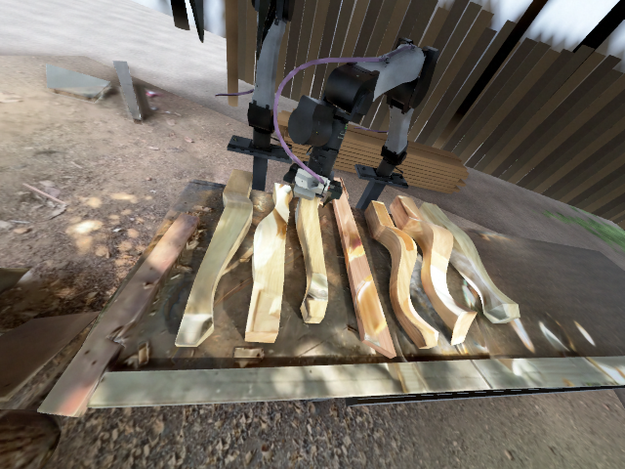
(1) Depth to the reddish wooden plank located at [379, 337], please.
Solution: About 0.373m
(2) When you look at this photo, can you tell me which of the two, point [211, 296] or the curved wooden furniture leg located at [395, 239], is positioned farther away from the camera that took it?
Solution: The curved wooden furniture leg located at [395, 239]
(3) What's the z-distance of point [403, 205] from the camera?
Solution: About 0.651m
(4) How far is the curved wooden furniture leg located at [395, 239] located from the large leg blank located at [274, 243]?
Solution: About 0.312m
(5) What distance separates point [260, 275] from the camera?
Solution: About 0.359m
(6) The large leg blank located at [274, 243] is how far from the camera?
Solution: About 0.397m
(7) I want the one farther from the camera, point [354, 78] or point [250, 327].
Solution: Point [354, 78]
